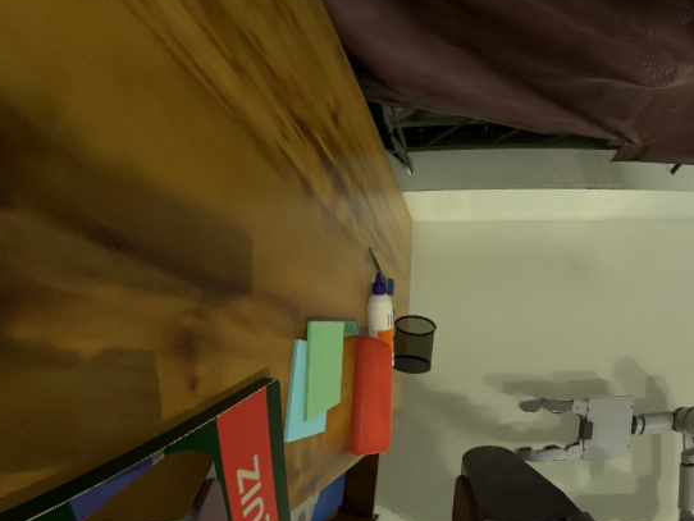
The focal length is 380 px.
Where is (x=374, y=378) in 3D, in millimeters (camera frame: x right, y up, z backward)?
(37, -157, -483)

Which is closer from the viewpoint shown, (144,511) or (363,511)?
(144,511)

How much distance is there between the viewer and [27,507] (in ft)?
0.269

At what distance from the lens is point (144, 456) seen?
0.141 metres

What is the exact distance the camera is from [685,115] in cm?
43.1

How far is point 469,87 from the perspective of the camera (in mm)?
507

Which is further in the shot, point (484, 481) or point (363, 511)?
point (363, 511)

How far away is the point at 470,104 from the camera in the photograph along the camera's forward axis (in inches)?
21.25

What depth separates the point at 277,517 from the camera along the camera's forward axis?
0.253 m

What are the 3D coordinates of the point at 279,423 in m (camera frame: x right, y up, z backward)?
(-0.052, -0.125, -0.267)

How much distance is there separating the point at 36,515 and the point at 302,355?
0.856ft

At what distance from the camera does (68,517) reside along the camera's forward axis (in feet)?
0.304

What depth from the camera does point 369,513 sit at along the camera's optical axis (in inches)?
29.94

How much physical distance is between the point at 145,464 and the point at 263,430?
0.370ft

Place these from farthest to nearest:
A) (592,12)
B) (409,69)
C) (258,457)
(409,69) > (592,12) > (258,457)

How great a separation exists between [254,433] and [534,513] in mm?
196

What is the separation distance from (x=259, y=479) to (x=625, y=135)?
759 mm
